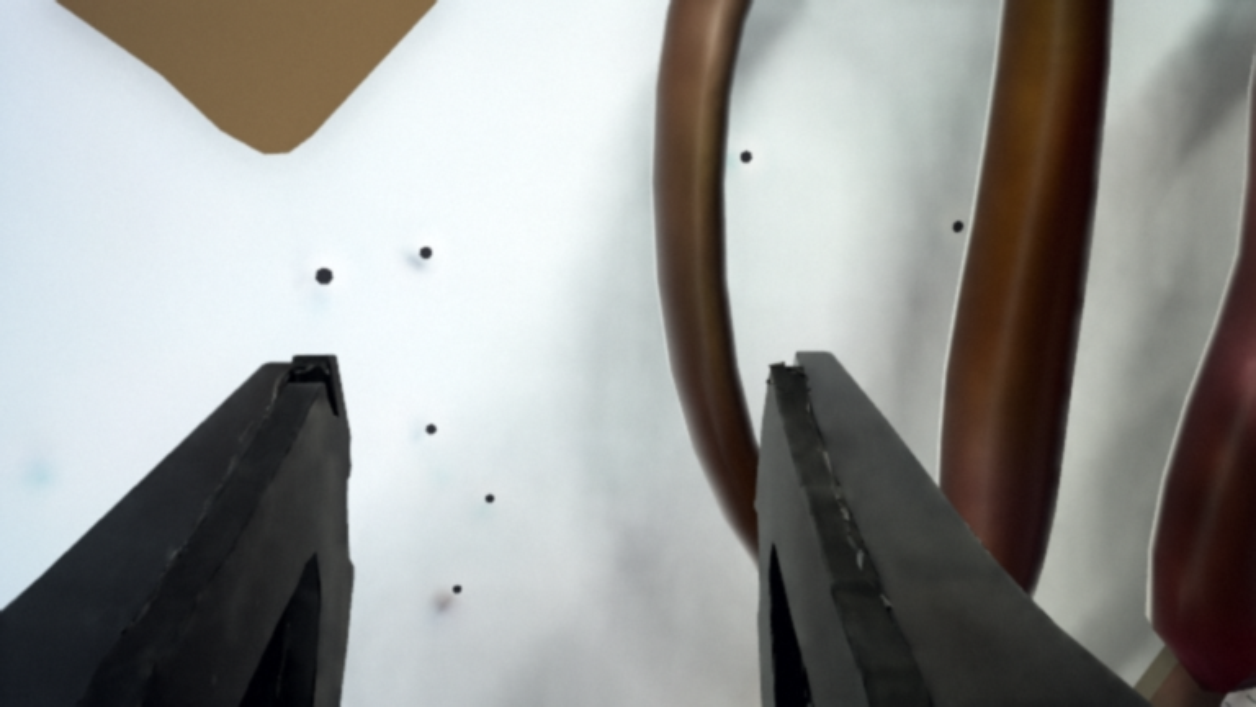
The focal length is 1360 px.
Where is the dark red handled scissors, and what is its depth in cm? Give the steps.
Pixel: (1029, 346)
Opposite edges: (958, 283), (1084, 301)
Span in the image = sqrt((1084 - 958)^2 + (301 - 283)^2) = 127 px
Physical span: about 1.4 cm
Depth = focal length * physical span / span in the image = 1360 * 1.4 / 127 = 15.0 cm
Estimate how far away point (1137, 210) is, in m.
0.203
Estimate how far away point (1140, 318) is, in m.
0.207
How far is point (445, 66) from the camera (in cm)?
17.6
